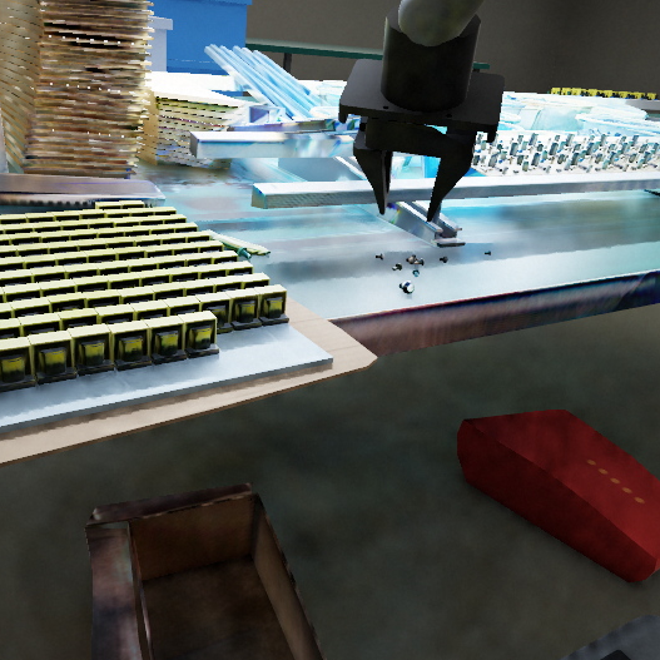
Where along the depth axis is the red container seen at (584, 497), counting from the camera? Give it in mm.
1268 mm.
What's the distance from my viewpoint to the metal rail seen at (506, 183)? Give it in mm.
684 mm.
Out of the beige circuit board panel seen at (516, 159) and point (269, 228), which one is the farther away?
The beige circuit board panel seen at (516, 159).
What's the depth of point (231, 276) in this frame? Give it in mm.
436 mm.
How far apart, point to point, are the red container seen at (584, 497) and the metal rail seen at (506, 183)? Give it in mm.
811 mm.
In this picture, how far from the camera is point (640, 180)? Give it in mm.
795 mm.
